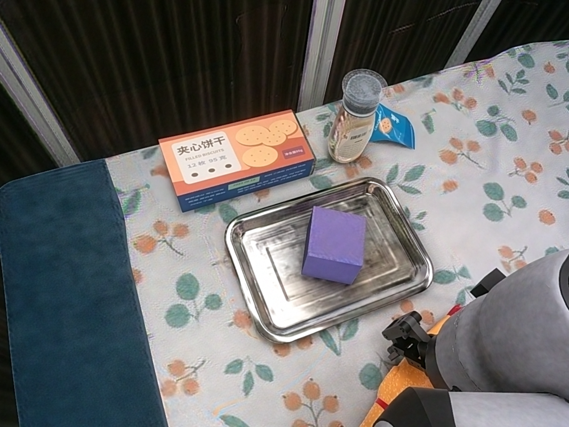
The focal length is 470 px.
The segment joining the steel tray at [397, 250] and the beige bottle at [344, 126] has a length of 187 millimetres.
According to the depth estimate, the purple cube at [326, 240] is 582 millimetres from the camera.
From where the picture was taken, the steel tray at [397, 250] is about 660 millimetres away.
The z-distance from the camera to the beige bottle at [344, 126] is 643 millimetres.
